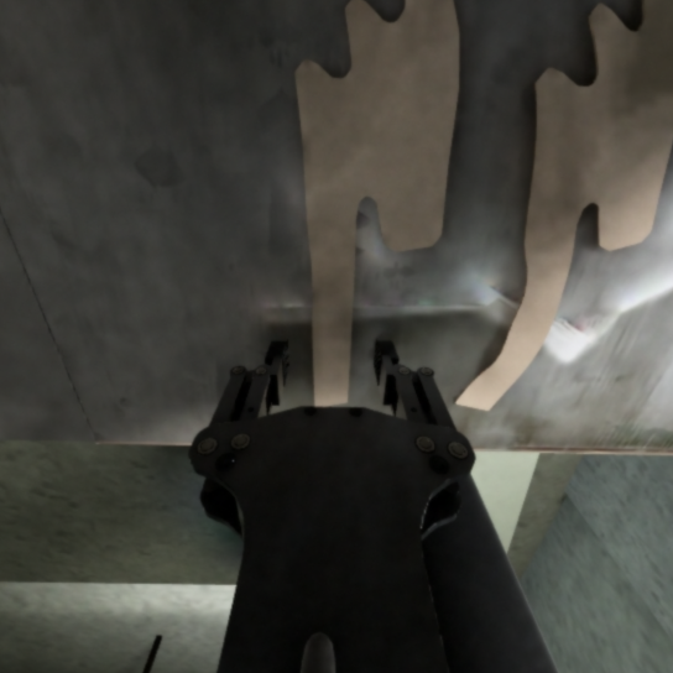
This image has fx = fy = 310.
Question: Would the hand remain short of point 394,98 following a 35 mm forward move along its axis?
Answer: No.

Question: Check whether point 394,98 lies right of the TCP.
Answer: Yes.

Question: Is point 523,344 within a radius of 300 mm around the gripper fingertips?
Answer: Yes.

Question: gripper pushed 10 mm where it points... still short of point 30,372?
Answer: Yes.

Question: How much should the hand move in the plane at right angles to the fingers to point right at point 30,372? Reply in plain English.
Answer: The offset is 204 mm to the left and 36 mm down.

